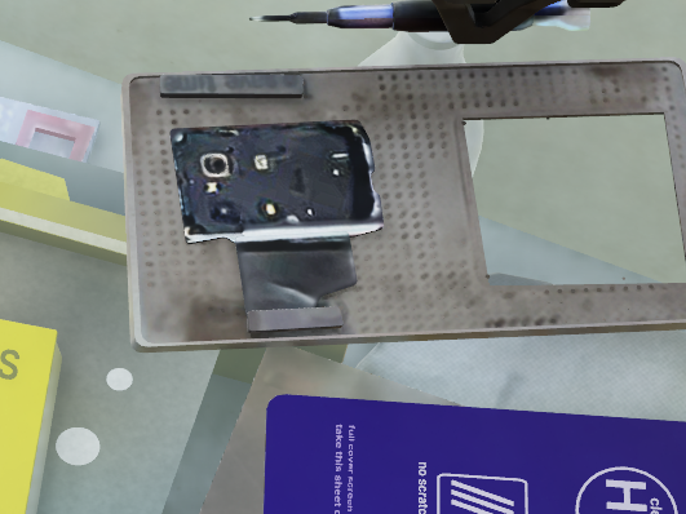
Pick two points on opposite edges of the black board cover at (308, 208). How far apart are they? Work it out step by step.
Actual size ≈ 6.8 cm
Edge pixels: (183, 227), (381, 198)
Size in the image = √((381 - 183)² + (227 - 198)²) = 200 px
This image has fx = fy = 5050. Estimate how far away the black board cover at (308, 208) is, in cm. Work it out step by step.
Distance = focal length × actual size / size in the image = 5050 × 6.8 / 200 = 171.7 cm
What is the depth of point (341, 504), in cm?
163.3
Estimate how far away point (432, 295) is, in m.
1.678
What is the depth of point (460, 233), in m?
1.694
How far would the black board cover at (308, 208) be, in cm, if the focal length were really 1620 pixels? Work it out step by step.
Distance = focal length × actual size / size in the image = 1620 × 6.8 / 200 = 55.1 cm
